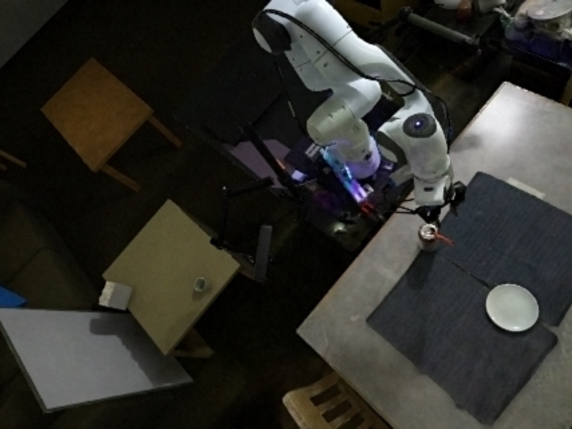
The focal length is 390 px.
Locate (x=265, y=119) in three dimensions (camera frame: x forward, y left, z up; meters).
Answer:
(1.768, 0.091, 0.431)

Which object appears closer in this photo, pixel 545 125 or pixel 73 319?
pixel 545 125

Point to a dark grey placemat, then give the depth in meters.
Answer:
[410, 318], 1.238 meters

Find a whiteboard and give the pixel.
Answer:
(114, 353)

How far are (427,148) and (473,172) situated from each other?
642 millimetres

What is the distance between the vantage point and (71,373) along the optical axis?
1.658 metres

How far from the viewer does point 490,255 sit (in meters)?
1.226

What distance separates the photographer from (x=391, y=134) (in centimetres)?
87.9

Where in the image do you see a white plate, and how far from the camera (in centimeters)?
[515, 304], 115.0 centimeters

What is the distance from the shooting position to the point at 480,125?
4.586 feet

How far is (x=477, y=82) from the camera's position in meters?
2.287

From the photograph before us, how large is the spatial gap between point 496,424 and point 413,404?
0.222 metres

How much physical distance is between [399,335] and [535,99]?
3.158 ft

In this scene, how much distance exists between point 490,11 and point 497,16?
0.151ft

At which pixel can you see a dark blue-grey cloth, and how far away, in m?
(551, 264), 1.161 m

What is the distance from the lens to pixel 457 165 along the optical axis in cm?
137.2

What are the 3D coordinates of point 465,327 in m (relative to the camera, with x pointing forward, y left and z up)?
(1.177, -0.550, -0.347)

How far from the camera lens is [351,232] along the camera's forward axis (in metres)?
1.435

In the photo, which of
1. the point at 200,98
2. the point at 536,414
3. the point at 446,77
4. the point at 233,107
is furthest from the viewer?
the point at 446,77

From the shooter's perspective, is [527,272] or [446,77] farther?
[446,77]

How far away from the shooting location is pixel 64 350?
175.3cm

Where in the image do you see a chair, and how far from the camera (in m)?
[299,404], 1.155 m
